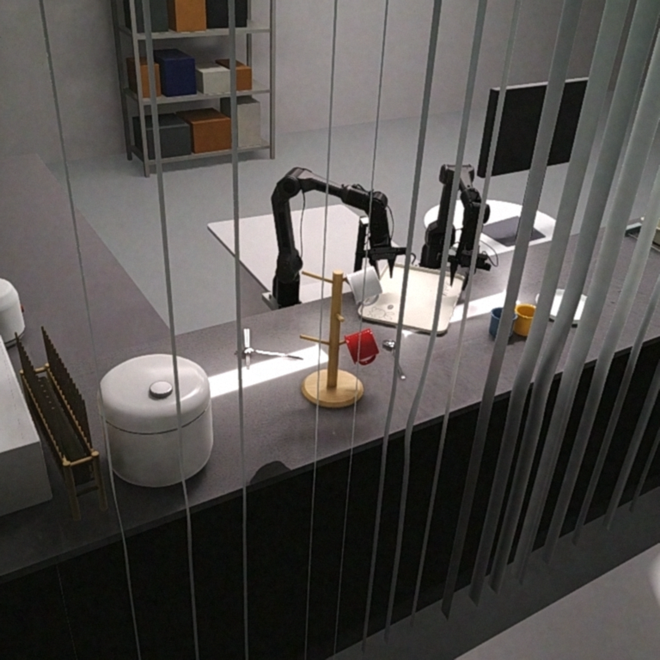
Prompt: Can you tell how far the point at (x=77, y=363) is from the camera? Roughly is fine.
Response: Approximately 1.8 metres

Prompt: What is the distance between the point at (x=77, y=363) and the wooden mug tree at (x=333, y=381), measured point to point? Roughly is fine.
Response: Approximately 0.7 metres

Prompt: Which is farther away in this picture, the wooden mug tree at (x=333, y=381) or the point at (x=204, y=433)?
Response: The wooden mug tree at (x=333, y=381)

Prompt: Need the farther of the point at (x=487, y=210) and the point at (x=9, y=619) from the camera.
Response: The point at (x=487, y=210)

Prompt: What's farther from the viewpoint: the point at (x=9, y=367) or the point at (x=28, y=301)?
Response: The point at (x=28, y=301)

